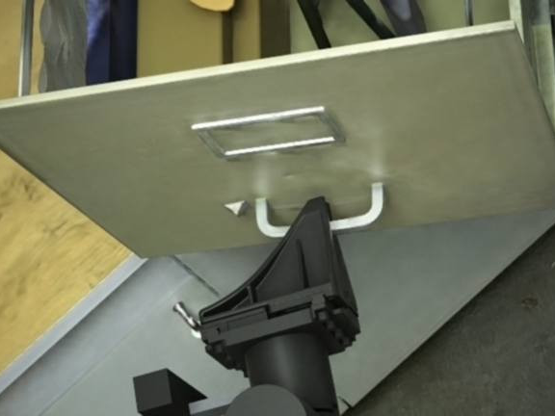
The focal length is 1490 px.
the spot at (487,273) observed depth (m) = 2.03
viewer distance to the spot at (171,346) (m) = 1.58
the spot at (247,273)–the spot at (171,346) distance (m) = 0.11
the spot at (237,233) z-depth (m) = 1.14
depth to the spot at (401,243) (m) = 1.77
larger camera distance the spot at (147,36) or the spot at (247,273) = spot at (247,273)
